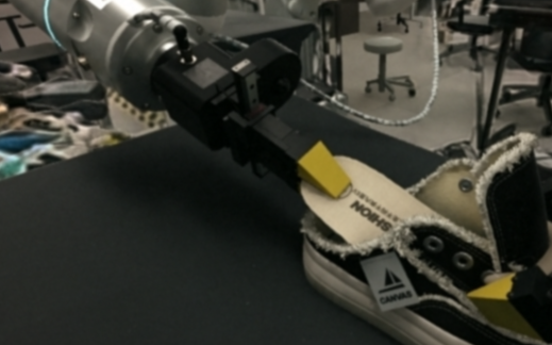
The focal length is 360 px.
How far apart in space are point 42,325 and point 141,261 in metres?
0.078

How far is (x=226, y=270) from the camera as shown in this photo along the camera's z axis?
32.8cm

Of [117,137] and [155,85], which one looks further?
[117,137]

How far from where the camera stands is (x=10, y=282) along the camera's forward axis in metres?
0.359

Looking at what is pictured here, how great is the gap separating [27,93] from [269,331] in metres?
1.184

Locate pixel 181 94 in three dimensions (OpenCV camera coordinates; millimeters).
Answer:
(-70, -63, 300)

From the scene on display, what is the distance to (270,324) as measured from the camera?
0.904ft

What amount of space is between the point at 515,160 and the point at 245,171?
1.118 feet

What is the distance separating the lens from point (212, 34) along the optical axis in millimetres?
490

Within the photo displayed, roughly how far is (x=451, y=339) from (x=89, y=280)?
0.971 feet

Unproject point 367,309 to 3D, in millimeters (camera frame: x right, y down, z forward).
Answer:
(69, 98, 252)

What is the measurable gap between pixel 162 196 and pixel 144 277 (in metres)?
0.123

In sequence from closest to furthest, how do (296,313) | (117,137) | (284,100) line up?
1. (296,313)
2. (284,100)
3. (117,137)

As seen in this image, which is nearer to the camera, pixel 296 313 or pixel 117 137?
pixel 296 313

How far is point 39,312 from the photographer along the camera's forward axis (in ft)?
1.064

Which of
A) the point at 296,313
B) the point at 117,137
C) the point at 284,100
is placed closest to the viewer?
the point at 296,313

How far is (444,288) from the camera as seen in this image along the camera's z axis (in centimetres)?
20.3

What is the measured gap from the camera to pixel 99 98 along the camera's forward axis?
1.280 m

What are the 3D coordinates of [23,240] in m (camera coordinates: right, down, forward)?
(-0.239, 0.065, 0.409)

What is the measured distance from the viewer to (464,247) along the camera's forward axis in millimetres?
188

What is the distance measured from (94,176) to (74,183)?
0.021m

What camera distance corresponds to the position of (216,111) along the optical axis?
297 mm
